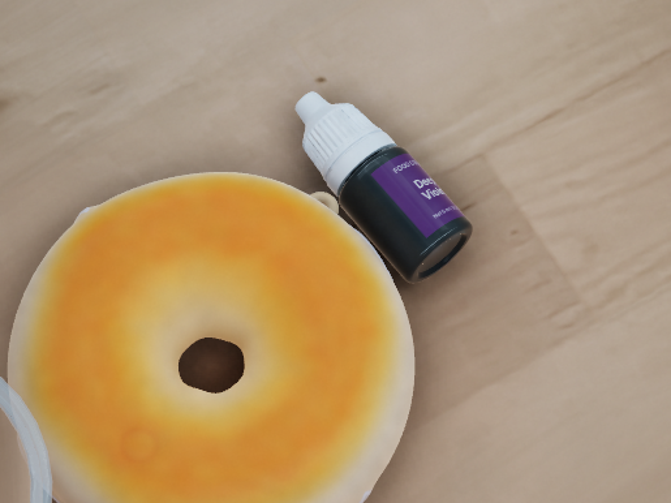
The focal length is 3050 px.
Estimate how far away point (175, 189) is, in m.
0.636
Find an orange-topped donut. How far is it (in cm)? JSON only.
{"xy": [132, 415], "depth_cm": 61.7}
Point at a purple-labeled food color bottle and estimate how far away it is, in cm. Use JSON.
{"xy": [399, 207], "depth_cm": 64.9}
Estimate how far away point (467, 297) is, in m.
0.662
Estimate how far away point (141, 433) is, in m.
0.615
